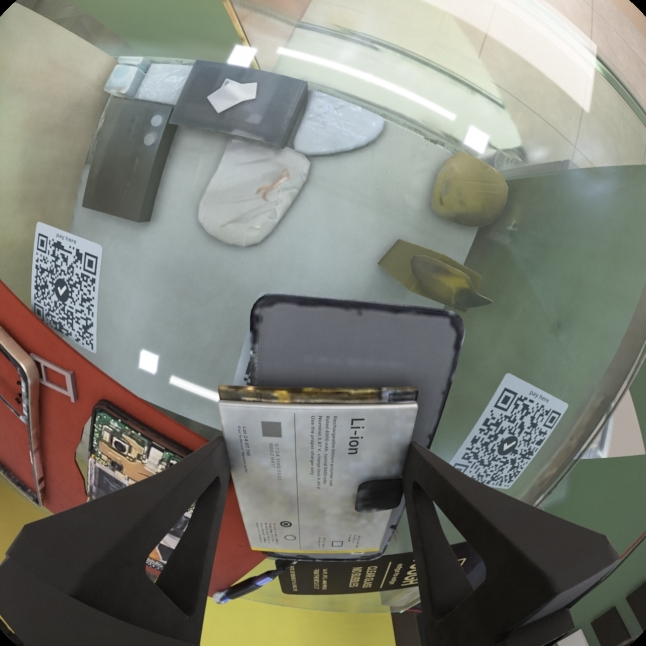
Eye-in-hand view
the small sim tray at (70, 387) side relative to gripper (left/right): Left
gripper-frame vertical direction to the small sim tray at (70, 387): Up
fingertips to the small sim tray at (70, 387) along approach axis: 1.1 cm
